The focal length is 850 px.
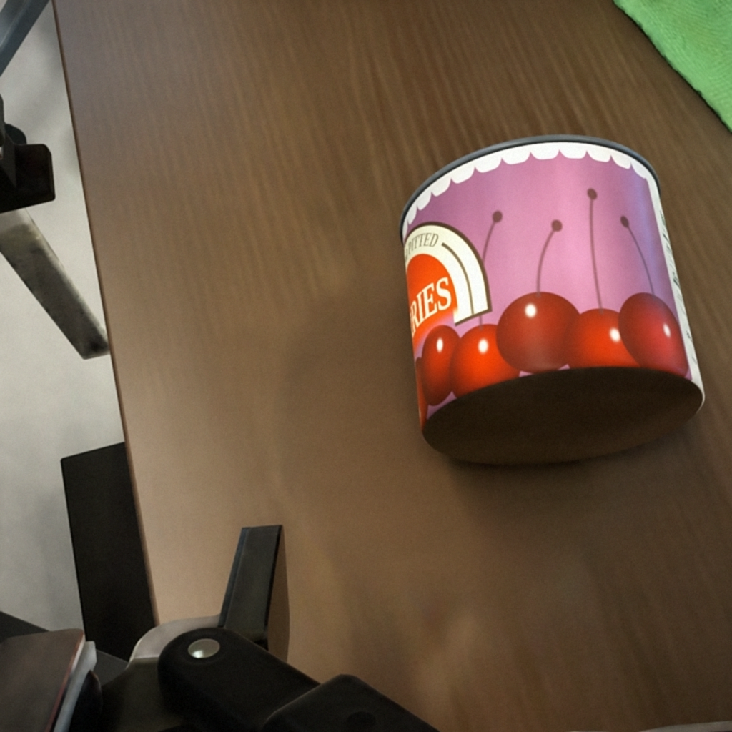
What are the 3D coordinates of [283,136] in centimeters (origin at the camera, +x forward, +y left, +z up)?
(27.1, 2.6, 7.4)

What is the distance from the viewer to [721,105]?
0.273m

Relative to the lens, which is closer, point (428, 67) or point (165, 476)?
point (165, 476)

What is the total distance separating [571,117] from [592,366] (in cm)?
13.7

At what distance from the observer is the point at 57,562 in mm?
923

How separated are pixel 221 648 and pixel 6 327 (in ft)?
3.384

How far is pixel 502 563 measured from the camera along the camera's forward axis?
214mm

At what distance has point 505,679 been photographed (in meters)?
0.202

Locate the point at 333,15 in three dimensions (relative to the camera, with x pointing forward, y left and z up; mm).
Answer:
(294, 11, 122)

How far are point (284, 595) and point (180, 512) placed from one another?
80 mm

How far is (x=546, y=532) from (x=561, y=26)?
0.581ft

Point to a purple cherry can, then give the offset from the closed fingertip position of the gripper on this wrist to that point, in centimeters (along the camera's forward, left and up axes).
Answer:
(570, 256), offset (0.7, -1.5, 5.5)

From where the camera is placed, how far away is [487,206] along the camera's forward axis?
0.186 meters

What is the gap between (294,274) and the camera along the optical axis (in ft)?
0.819

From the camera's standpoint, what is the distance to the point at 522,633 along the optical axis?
0.207m

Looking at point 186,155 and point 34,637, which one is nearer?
point 34,637

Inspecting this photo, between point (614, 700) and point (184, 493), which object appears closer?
point (614, 700)

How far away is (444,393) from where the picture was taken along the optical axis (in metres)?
0.181
